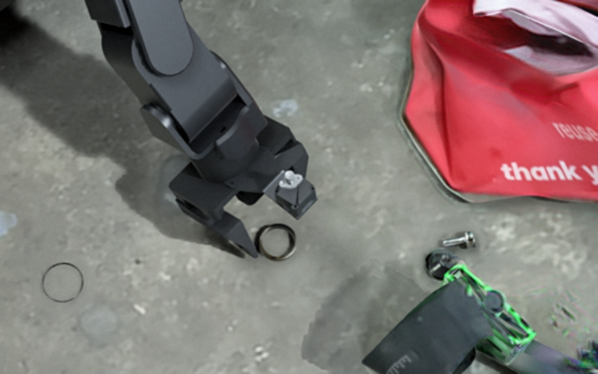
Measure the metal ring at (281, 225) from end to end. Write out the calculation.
Real size ≈ 3.5 cm
Edges: (278, 223), (278, 261)
Size in the image = 261 − 223 = 38 px
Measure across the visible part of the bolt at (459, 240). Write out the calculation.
Real size ≈ 3.0 cm
Edges: (442, 243), (474, 239)
Size in the image = √((474 − 442)² + (243 − 239)²) = 32 px
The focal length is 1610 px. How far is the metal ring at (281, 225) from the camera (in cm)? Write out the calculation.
Depth = focal length × real size ÷ size in the image = 1610 × 3.5 ÷ 38 = 148.3 cm
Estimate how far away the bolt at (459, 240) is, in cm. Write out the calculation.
Depth = focal length × real size ÷ size in the image = 1610 × 3.0 ÷ 32 = 150.9 cm
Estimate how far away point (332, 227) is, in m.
1.471
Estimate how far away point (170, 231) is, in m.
1.467
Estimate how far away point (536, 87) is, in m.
1.379
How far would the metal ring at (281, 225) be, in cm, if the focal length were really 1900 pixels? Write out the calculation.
Depth = focal length × real size ÷ size in the image = 1900 × 3.5 ÷ 38 = 175.0 cm
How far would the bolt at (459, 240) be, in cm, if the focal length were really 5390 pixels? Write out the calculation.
Depth = focal length × real size ÷ size in the image = 5390 × 3.0 ÷ 32 = 505.3 cm
